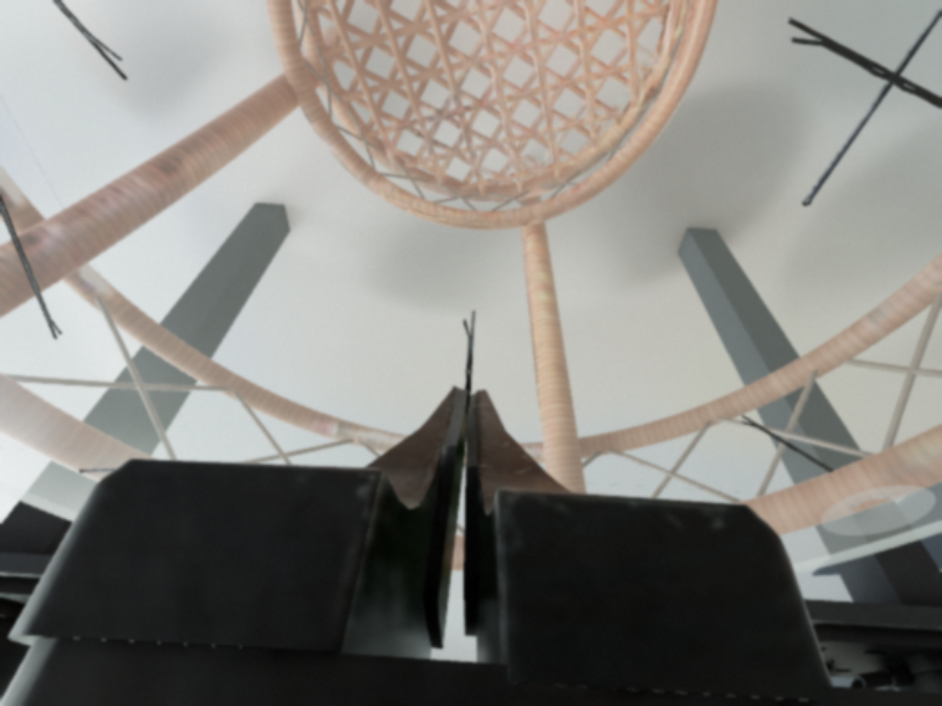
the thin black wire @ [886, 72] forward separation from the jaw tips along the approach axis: 0.028 m
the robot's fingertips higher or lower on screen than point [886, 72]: Lower
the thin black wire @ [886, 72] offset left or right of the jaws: Right by 0.084 m
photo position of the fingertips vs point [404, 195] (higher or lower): Lower
